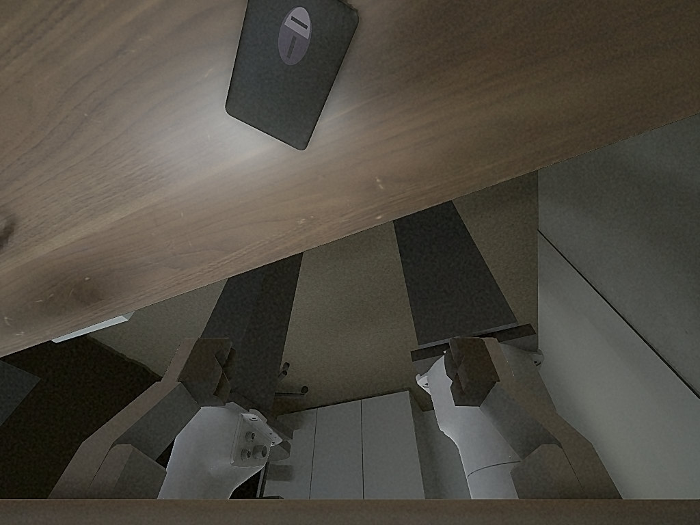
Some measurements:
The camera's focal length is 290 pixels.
Of pixel [51, 57] and pixel [387, 312], the one in front from the camera's view is pixel [51, 57].
Of the two, the flat black rectangle @ [279, 72] and pixel [270, 255], the farther is pixel [270, 255].
Pixel [550, 401] and the flat black rectangle @ [279, 72] are 46 centimetres apart.
The distance of pixel [541, 55] from pixel [306, 510] is about 28 centimetres.
In this photo, of pixel [625, 175] and pixel [541, 55], the one closer to the camera is pixel [541, 55].
Measured point to point, pixel [387, 312] and pixel [270, 255] are 146 centimetres apart.
Depth-wise, of pixel [306, 510] and pixel [550, 401], the nearer is pixel [306, 510].
Between pixel [51, 57] and pixel [625, 175], the distance is 104 centimetres.
